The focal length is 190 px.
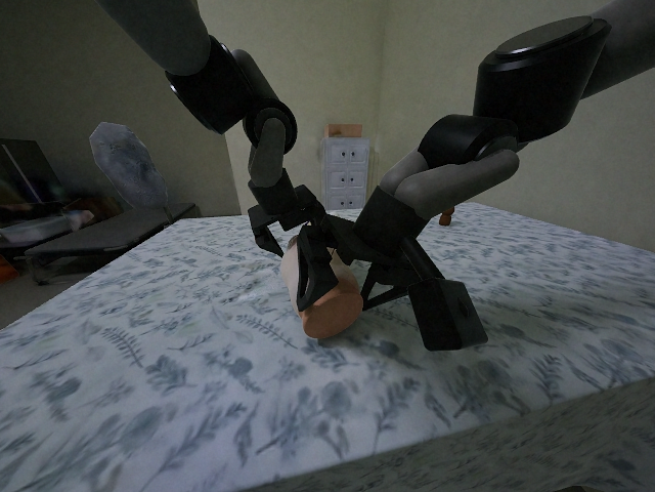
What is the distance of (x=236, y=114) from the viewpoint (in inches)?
8.00

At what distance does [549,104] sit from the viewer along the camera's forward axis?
0.133m

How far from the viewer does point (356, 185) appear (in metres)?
1.691

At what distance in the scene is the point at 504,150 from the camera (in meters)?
0.138

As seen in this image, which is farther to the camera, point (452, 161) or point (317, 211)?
point (317, 211)

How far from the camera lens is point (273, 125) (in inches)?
8.01

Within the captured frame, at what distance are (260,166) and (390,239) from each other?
6.79 inches

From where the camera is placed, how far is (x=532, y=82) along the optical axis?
127 mm

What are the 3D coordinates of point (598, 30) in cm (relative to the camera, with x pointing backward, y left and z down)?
(-11.3, -15.7, -12.5)

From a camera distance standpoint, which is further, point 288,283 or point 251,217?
point 251,217

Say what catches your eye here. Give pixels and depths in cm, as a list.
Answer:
- brown box [341, 132]: 151.0 cm
- covered fan [139, 166]: 130.9 cm

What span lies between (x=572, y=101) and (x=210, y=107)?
0.286 meters

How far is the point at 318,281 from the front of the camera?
0.151 metres

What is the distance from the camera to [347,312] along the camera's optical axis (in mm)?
236

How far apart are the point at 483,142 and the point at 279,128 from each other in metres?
0.183

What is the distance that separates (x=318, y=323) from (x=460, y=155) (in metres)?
0.205

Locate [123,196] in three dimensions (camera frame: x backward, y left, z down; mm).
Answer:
(-1397, 1467, -357)

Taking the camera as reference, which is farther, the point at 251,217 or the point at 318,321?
the point at 251,217
